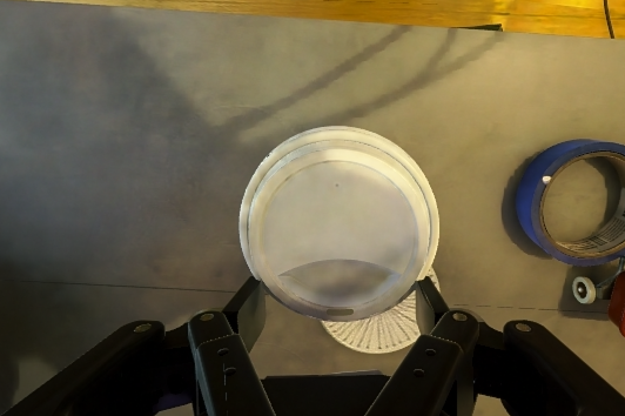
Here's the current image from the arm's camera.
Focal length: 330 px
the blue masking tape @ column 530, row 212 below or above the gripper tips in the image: above
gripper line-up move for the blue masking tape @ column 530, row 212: 0.136 m right / 0.023 m up
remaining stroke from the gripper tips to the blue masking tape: 0.080 m
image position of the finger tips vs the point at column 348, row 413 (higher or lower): higher
